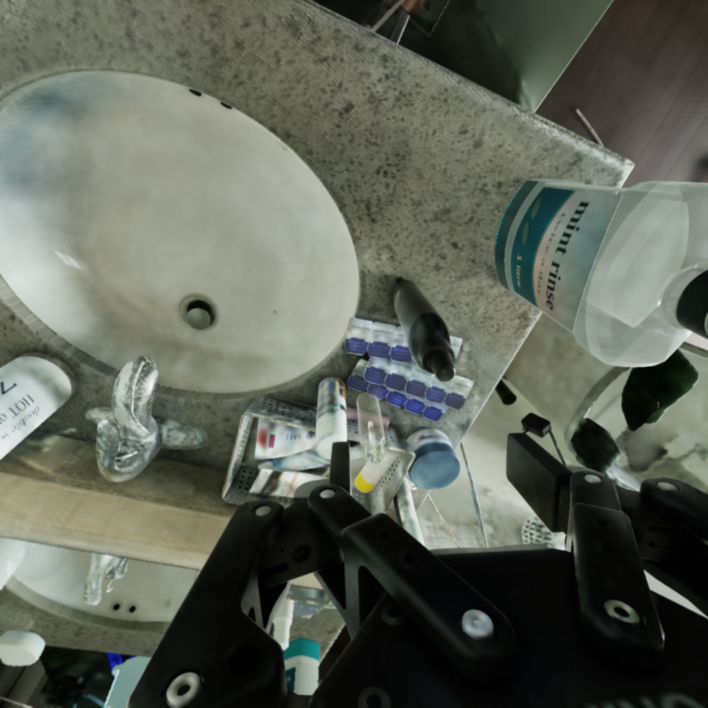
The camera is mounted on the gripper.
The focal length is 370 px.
(1) Determine how far the end effector tips are from the white capped small bottle @ (337, 399). No need to be exact. Tell me briefly.
Solution: Around 28 centimetres to the white capped small bottle @ (337, 399).
(2) How far is the clear mouthwash bottle @ (596, 274) from the end effector fingertips? No need to be exact. Tell me briefly.
Solution: Roughly 19 centimetres.
(3) In this image, is the chrome faucet @ (126, 403) less than 25 centimetres from the tips of the fingers?
Solution: No.
(4) how much do we translate the arm in the plane at right angles to the fingers to target point (364, 284)
No need to be exact. Tell me briefly.
Solution: Translate 1 centimetre to the left and 7 centimetres up.
(5) Still short of point (364, 284) after the jaws advance 13 centimetres straight ahead?
Solution: Yes.
(6) Quick one: fingertip distance to point (370, 346)? No need to be exact. Tell me briefly.
Solution: Roughly 30 centimetres.
(7) Fingertips: closer than 71 centimetres to point (393, 178)?
Solution: Yes.
